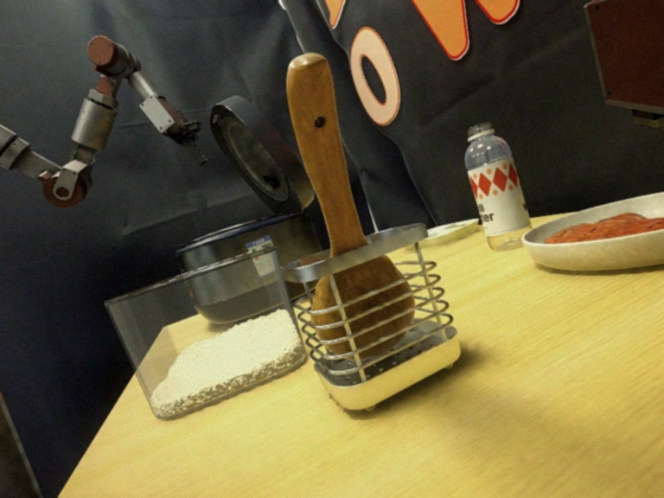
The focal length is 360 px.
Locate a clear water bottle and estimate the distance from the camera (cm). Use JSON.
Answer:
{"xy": [504, 206], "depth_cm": 54.0}

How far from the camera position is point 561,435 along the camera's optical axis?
0.544ft

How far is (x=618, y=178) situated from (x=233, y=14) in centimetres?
153.6

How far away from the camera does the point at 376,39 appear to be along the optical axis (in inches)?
41.88

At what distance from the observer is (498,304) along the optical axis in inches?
13.68

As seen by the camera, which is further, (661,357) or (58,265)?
(58,265)

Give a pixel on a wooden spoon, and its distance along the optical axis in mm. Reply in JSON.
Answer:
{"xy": [312, 87], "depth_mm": 160}

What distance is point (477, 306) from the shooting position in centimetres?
36.1

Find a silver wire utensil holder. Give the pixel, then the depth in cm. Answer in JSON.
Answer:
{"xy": [437, 342], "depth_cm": 27.5}

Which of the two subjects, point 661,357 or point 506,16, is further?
point 506,16

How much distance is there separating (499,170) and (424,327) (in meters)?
0.34

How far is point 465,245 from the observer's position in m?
0.71

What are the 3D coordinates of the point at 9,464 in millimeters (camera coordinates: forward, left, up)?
(413, 365, -245)

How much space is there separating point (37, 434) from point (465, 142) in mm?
1619

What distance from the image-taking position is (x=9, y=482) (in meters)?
0.41

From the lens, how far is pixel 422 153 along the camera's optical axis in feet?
3.79

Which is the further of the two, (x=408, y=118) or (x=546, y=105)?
(x=408, y=118)

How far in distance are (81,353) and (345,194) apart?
1.35 m

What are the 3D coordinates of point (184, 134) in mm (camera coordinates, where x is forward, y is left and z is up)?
(906, 366, 285)

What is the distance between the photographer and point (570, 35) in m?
0.62
